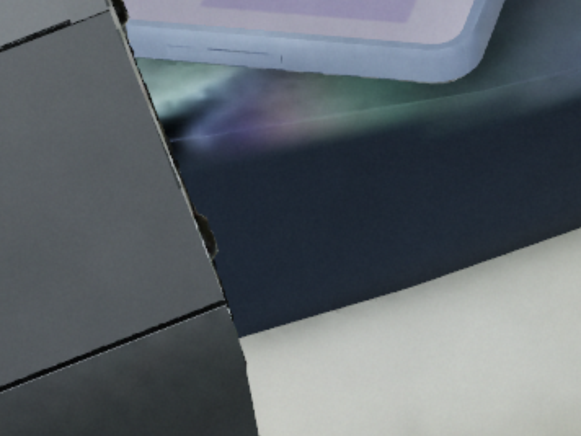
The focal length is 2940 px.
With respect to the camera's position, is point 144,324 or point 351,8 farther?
point 351,8

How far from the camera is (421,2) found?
1.983ft

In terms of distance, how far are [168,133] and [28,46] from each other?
13.37 inches

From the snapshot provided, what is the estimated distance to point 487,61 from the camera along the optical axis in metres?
0.609

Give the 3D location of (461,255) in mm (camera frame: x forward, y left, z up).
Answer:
(640, -37, -8)

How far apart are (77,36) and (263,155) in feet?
1.133

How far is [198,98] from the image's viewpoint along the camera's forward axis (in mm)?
605

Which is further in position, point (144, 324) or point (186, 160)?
point (186, 160)

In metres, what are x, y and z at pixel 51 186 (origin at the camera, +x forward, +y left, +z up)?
(0.264, 0.021, 0.003)

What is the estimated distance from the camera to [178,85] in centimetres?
60.9

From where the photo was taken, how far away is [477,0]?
603 millimetres

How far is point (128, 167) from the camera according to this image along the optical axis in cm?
26.4

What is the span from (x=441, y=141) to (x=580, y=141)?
0.032 m

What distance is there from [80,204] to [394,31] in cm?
33.8

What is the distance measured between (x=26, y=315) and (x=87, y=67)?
24 millimetres

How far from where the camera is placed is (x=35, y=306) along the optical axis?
0.878 feet

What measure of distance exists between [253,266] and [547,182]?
2.58 inches

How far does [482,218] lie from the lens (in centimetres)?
63.2

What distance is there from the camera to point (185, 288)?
26.9cm

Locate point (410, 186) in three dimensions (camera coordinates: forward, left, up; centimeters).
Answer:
(62.0, -2.5, 0.7)
